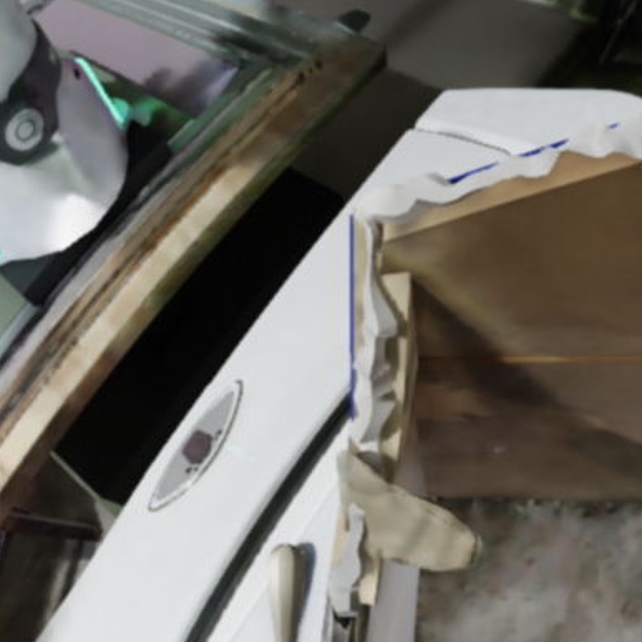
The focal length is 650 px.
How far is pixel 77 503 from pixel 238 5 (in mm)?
1024

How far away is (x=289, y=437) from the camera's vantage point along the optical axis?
34.2cm

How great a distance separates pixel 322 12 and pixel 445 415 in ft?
6.219

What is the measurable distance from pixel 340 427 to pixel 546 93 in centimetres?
27.2

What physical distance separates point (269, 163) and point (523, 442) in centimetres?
49.4

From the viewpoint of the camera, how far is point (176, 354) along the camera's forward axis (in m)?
0.775

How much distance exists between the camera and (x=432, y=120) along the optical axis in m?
0.477

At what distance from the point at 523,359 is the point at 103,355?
1.603 feet

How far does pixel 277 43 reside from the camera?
23.12 inches

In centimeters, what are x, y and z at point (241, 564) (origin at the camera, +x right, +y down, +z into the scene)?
(-4.7, 13.3, 34.0)

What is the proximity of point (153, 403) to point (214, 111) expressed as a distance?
1.183ft

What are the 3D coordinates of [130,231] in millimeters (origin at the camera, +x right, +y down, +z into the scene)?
(-155, -72, 510)

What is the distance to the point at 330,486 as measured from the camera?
12.90 inches

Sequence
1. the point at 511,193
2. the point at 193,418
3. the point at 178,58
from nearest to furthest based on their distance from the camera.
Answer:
the point at 511,193, the point at 193,418, the point at 178,58

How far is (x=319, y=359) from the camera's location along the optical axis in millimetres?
367

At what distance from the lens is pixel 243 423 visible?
37.3cm

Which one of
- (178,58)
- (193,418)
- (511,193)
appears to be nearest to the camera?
(511,193)

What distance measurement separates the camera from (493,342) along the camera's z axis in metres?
0.062

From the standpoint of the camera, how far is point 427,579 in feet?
0.484

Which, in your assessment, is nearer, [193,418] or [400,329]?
[400,329]

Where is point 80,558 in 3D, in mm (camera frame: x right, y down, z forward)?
(-505, 472, 1214)
